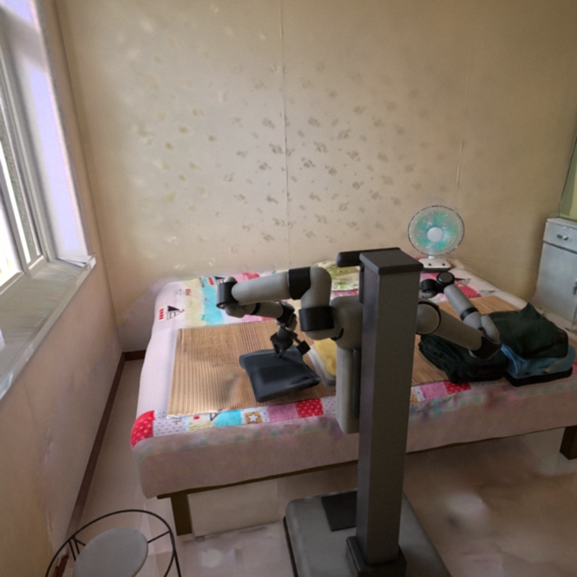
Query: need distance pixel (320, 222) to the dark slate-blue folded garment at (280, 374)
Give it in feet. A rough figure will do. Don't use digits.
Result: Five feet.
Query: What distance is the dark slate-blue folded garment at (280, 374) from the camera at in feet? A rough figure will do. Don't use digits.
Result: Five feet.
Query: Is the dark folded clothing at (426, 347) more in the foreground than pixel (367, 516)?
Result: Nope.
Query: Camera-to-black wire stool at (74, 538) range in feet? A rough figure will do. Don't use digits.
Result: Four feet.
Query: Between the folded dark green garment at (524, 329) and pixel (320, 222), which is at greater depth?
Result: Pixel (320, 222).
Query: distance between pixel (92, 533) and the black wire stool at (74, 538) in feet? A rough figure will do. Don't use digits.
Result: Two feet.
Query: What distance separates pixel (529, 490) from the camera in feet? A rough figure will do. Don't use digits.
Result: Six feet.
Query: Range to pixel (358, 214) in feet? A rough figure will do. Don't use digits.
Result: Ten feet.
